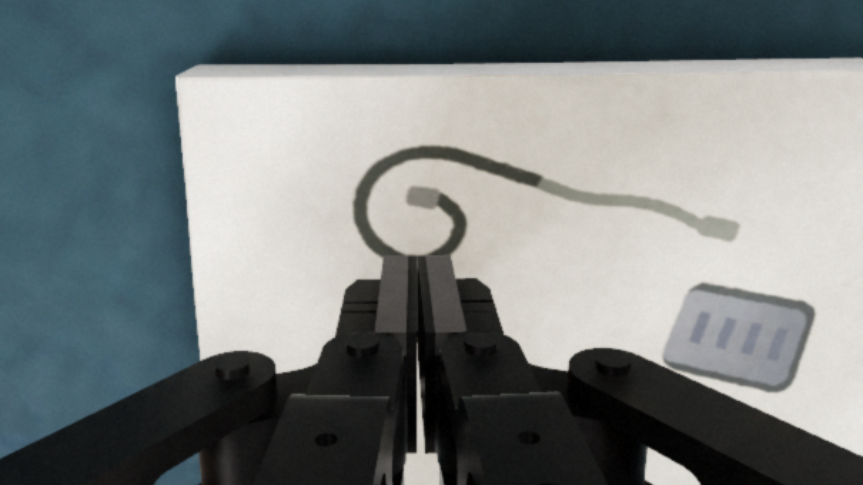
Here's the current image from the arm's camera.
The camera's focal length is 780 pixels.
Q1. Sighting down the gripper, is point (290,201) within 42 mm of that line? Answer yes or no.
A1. yes

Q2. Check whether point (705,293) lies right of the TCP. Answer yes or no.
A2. yes

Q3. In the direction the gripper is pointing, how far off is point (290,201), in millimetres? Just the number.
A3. 31

